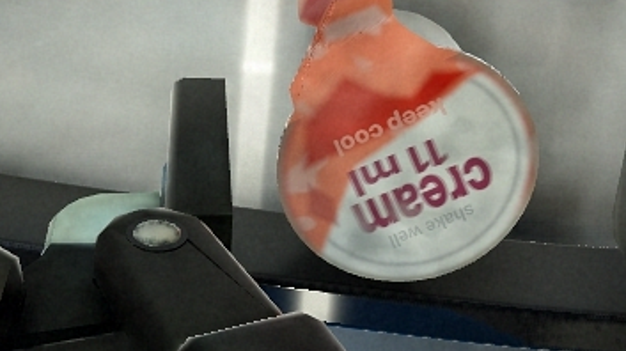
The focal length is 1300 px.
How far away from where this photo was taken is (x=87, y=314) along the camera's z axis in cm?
11.8

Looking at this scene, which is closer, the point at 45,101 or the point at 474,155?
the point at 474,155

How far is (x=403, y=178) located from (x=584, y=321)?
1.39 inches

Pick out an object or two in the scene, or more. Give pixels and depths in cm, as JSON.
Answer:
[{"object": "small creamer cup", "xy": [398, 171], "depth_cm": 17.3}]

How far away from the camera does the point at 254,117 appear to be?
19.9cm

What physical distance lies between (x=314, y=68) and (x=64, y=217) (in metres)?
0.046

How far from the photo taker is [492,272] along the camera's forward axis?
193 millimetres

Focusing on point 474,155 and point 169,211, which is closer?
point 169,211

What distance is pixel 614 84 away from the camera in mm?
201

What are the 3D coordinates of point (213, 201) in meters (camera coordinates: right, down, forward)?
(-0.010, 0.003, 0.133)

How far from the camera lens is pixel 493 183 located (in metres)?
0.176

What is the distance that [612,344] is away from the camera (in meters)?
0.188

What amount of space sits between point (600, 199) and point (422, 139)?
0.050 m

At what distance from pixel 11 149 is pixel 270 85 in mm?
41

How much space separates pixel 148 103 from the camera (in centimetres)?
19.6

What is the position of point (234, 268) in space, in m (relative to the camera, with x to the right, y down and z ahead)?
(-0.007, 0.008, 0.117)

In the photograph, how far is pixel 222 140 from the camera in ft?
0.477

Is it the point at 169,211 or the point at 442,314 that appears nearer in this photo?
the point at 169,211
